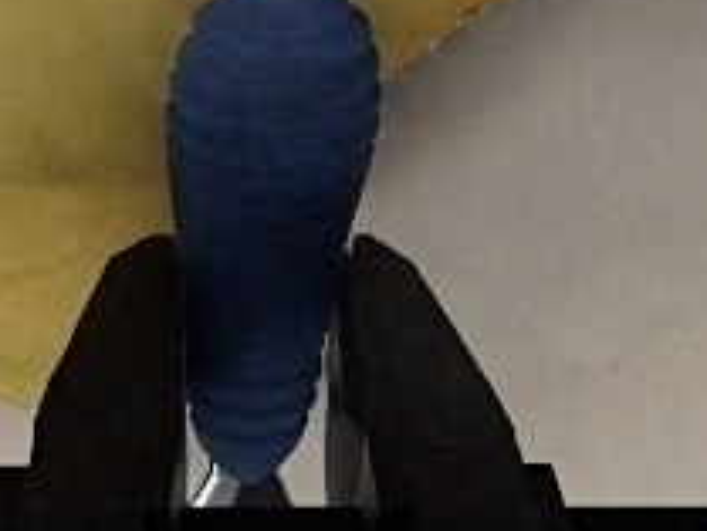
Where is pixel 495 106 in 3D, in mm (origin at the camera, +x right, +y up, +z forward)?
(22, 25, 161)

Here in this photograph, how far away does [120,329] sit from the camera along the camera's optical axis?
0.115 meters

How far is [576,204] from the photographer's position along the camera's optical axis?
178 millimetres

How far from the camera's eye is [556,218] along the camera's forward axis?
0.588 feet

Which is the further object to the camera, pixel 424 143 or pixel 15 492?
pixel 424 143

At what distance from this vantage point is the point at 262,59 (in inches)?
3.63

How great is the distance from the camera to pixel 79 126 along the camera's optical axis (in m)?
0.131

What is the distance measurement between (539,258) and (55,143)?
0.092 meters

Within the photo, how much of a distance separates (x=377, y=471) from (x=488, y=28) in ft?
0.250

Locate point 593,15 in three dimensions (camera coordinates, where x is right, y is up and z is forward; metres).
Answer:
(0.035, 0.037, 0.153)

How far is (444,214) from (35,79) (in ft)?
0.252

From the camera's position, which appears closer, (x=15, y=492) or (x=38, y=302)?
(x=15, y=492)

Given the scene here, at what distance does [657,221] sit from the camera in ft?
0.599

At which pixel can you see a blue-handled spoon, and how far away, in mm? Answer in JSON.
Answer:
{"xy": [258, 79], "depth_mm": 95}

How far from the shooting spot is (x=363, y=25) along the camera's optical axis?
9.6cm

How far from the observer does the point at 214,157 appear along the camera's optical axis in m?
0.105
